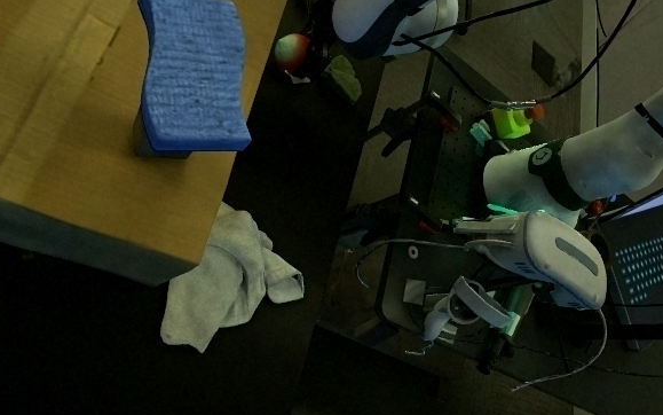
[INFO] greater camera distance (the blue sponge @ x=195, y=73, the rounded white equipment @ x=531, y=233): rounded white equipment
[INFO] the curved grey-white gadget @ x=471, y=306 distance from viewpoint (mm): 590
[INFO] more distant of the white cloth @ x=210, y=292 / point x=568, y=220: point x=568, y=220
